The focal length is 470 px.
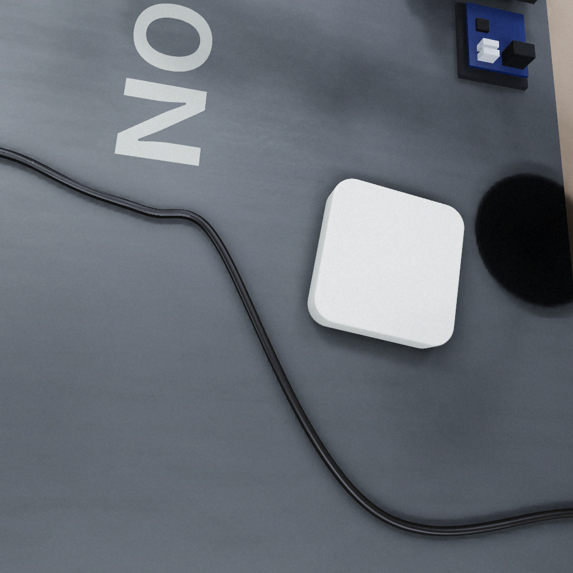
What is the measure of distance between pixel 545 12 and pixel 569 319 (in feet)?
0.65

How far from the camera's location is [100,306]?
20.9cm

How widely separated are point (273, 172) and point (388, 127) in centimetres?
7.2

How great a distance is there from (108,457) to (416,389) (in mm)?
143

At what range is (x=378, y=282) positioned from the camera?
0.733ft

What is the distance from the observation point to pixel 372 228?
0.751ft

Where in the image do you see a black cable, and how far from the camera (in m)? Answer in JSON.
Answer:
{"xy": [28, 162], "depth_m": 0.212}

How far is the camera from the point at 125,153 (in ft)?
0.74

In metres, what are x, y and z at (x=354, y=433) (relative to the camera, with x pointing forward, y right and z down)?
(0.220, 0.032, 0.068)

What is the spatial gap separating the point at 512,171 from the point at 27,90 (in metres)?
0.26

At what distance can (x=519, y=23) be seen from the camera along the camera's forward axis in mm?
285

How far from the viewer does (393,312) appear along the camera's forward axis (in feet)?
0.73

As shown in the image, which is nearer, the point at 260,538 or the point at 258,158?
the point at 260,538

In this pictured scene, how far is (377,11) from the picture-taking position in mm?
276

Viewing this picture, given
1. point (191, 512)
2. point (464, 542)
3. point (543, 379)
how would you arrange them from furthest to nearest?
point (543, 379)
point (464, 542)
point (191, 512)

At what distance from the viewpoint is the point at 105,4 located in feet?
0.79

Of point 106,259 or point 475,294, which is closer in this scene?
point 106,259

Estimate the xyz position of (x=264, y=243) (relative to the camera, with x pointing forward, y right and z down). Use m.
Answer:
(0.231, -0.011, -0.021)
